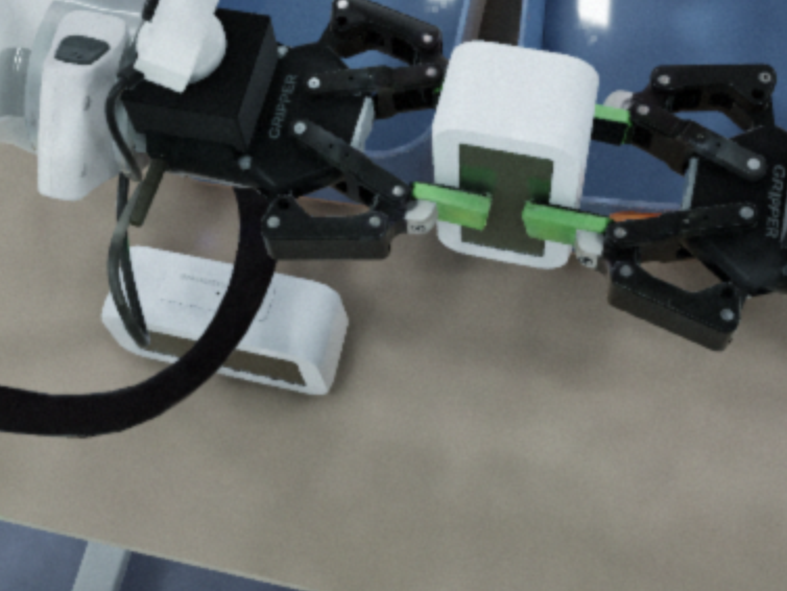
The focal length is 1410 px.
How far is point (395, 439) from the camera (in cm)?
82.7
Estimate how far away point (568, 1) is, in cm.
93.5
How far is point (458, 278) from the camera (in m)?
0.868
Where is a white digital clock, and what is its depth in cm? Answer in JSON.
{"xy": [525, 97], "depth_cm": 61.1}
